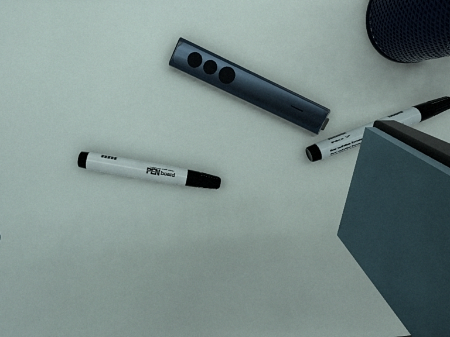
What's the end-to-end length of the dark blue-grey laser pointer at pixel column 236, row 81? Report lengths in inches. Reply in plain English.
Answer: Probably 6.0 in.
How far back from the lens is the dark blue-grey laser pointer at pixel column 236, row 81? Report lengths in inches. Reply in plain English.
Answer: About 10.7 in.
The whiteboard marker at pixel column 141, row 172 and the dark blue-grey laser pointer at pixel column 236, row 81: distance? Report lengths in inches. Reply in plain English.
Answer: My estimate is 4.6 in.
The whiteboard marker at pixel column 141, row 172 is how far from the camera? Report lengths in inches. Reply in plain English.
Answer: The camera is 11.2 in from the whiteboard marker at pixel column 141, row 172.
